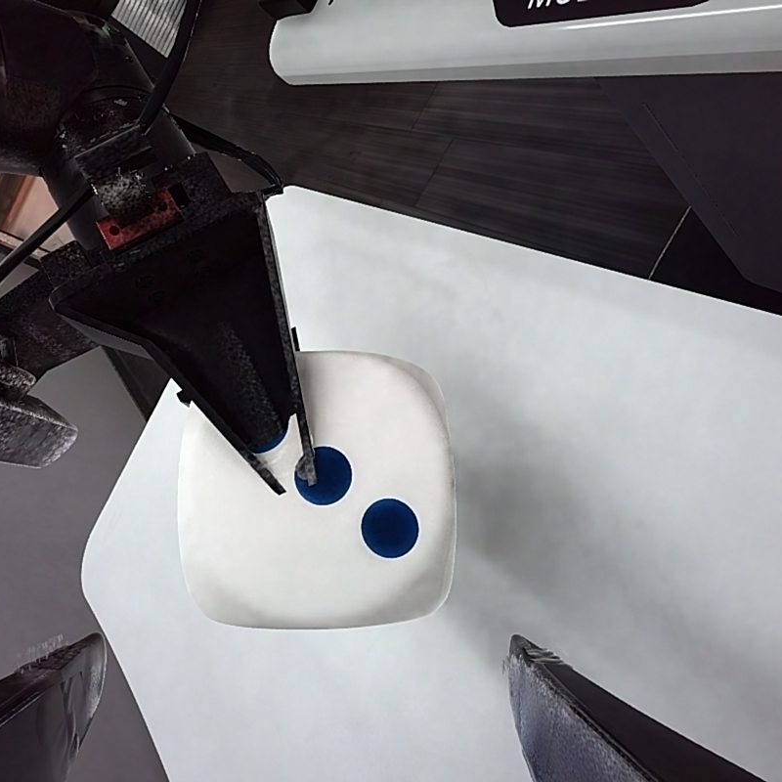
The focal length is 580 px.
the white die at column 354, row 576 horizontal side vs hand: right
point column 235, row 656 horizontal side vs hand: left
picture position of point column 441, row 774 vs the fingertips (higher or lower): lower
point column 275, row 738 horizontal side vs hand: left
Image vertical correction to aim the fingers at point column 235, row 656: down
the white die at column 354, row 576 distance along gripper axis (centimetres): 3
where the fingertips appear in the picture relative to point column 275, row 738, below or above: above
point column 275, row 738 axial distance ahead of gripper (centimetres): 18
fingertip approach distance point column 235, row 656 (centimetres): 23
